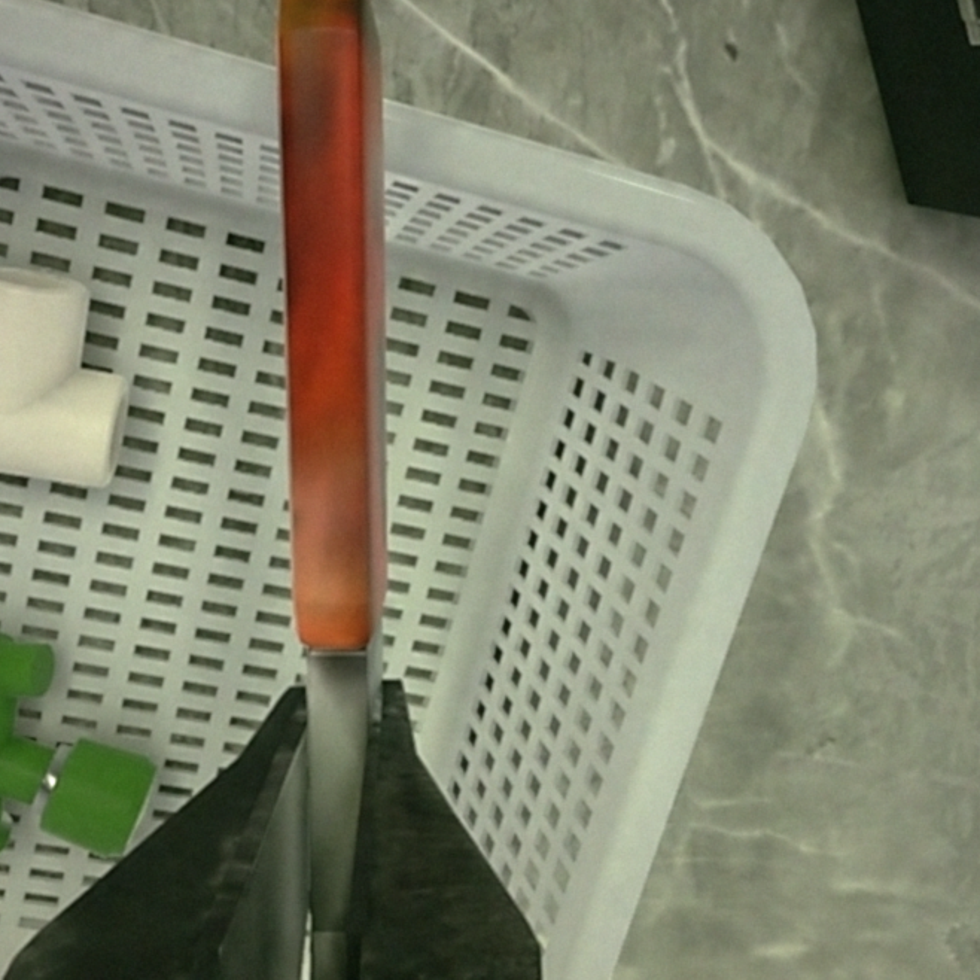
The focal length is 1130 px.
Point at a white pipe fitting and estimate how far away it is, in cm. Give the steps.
Location: (70, 429)
Endpoints: (21, 474), (52, 274)
Apparent span = sqrt((52 - 21)^2 + (474 - 274)^2) = 202 px
Physical span: about 6.0 cm
Depth = focal length * physical span / apparent span = 1130 * 6.0 / 202 = 33.6 cm
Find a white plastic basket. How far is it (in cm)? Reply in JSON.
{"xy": [679, 267], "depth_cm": 27.6}
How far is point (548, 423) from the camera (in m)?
0.37
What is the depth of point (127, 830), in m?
0.36
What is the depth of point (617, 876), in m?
0.30
